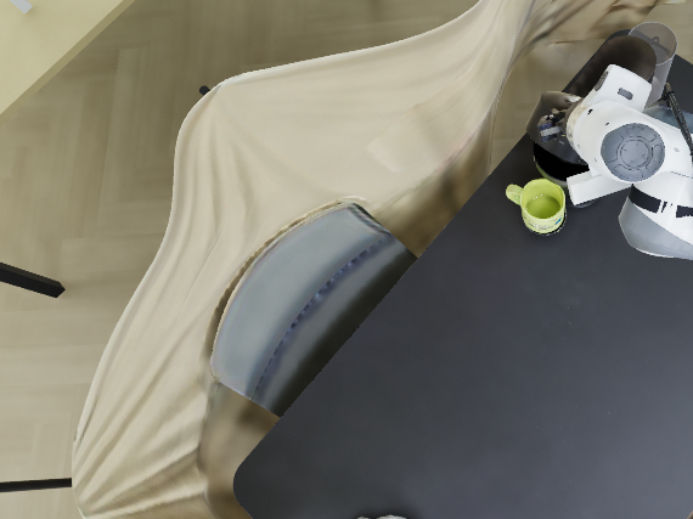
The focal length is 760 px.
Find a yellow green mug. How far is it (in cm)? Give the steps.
Position in the image: (540, 203)
Edges: (528, 183), (557, 227)
Apparent size = sqrt((557 - 528)^2 + (227 - 183)^2) = 53 px
Actual size: about 11.0 cm
Distance from the camera = focal length * actual size / apparent size = 760 * 11.0 / 53 = 157.7 cm
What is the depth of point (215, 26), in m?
2.800
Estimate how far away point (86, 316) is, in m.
2.496
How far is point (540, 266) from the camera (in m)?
1.559
